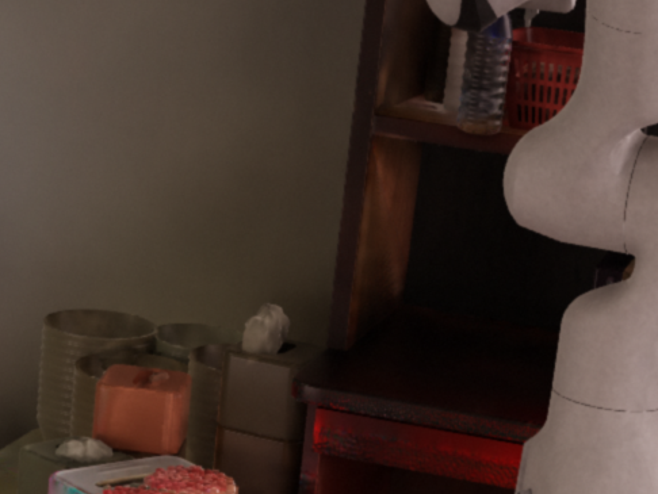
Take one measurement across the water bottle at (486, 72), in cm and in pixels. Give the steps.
True size ≈ 5.2 cm
Edges: (464, 70), (507, 75)
Apparent size = √((507 − 464)² + (75 − 70)²) = 43 px
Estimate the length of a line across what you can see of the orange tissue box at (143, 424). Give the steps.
True size ≈ 12.5 cm
Edges: (93, 427), (188, 423)
Apparent size = √((188 − 93)² + (427 − 423)²) = 95 px
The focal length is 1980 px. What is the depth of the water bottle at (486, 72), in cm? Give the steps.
Distance = focal length × true size / apparent size = 1980 × 5.2 / 43 = 239.4 cm
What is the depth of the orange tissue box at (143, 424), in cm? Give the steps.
Distance = focal length × true size / apparent size = 1980 × 12.5 / 95 = 260.5 cm
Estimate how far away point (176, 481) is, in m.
2.257
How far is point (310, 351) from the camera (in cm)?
255.9
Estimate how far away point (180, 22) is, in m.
3.146
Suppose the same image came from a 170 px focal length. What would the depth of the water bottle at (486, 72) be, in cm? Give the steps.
Distance = focal length × true size / apparent size = 170 × 5.2 / 43 = 20.6 cm
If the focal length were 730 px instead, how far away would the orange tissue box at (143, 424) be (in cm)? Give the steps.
Distance = focal length × true size / apparent size = 730 × 12.5 / 95 = 96.1 cm
